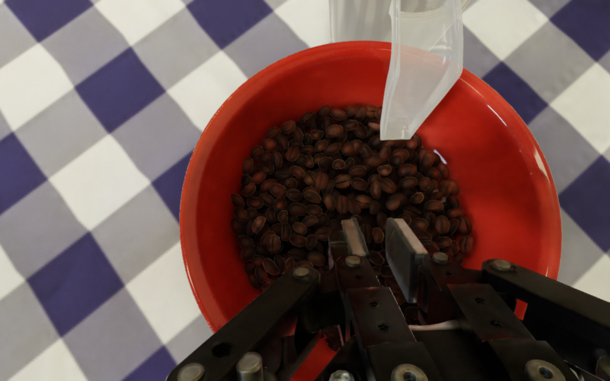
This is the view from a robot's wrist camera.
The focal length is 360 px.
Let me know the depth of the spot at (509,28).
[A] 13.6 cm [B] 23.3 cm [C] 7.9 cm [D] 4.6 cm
[B] 23.3 cm
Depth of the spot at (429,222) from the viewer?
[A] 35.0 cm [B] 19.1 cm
[B] 19.1 cm
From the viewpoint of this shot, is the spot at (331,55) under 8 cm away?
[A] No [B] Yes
[A] No
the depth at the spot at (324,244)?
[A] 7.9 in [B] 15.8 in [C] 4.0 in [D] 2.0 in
[A] 7.9 in
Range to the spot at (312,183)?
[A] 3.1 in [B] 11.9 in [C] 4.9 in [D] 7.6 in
[D] 7.6 in
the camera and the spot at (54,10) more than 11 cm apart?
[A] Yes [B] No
[A] Yes
